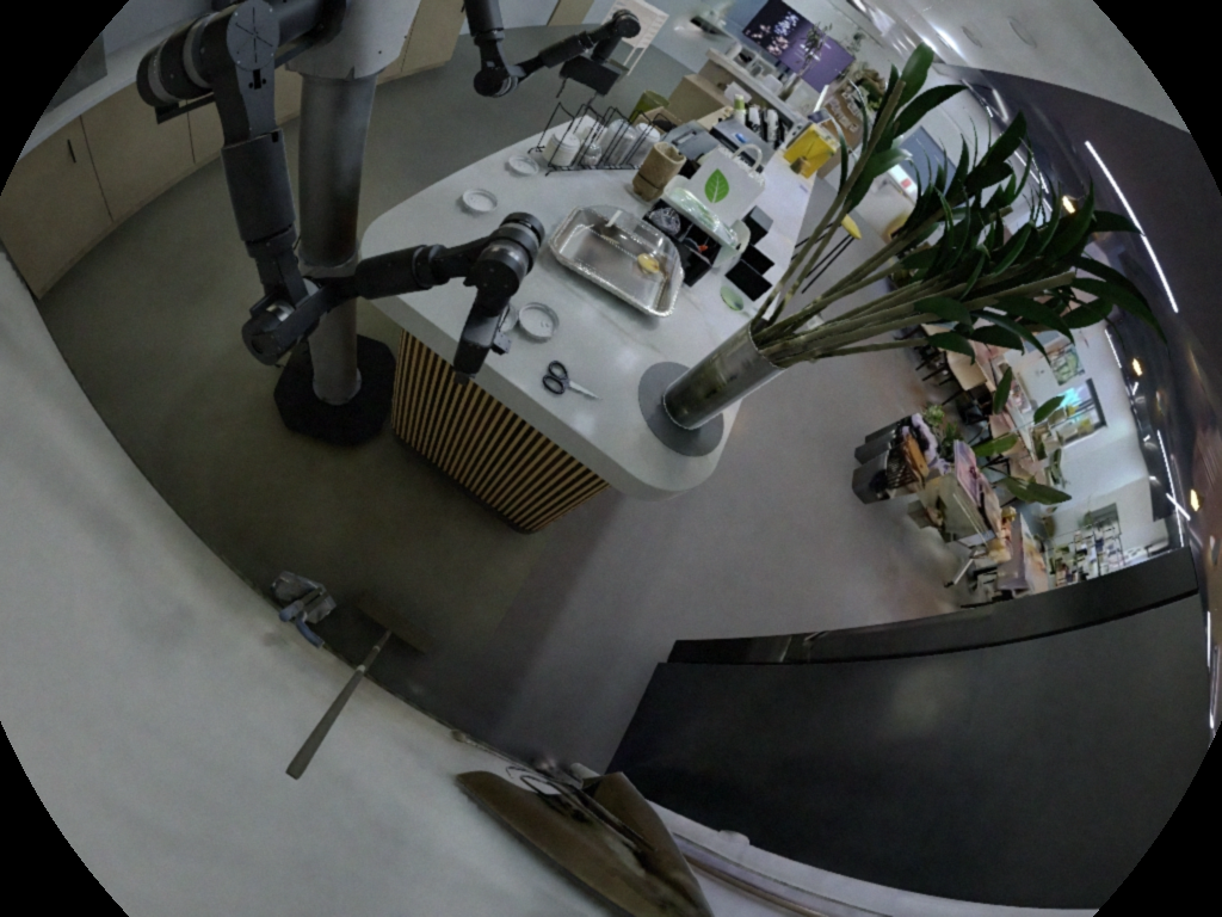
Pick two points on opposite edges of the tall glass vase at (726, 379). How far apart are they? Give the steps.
Real size ≈ 11.6 cm
Opposite edges: (708, 353), (740, 399)
Size in the image = √((740 - 708)² + (399 - 353)²) = 56 px
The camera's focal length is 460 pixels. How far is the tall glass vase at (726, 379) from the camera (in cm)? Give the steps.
Depth = focal length · real size / size in the image = 460 · 11.6 / 56 = 95.3 cm
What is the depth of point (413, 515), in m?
1.677
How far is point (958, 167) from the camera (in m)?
0.474
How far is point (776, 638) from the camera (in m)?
1.428
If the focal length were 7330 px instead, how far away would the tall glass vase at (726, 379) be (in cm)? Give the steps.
Depth = focal length · real size / size in the image = 7330 · 11.6 / 56 = 1518.4 cm
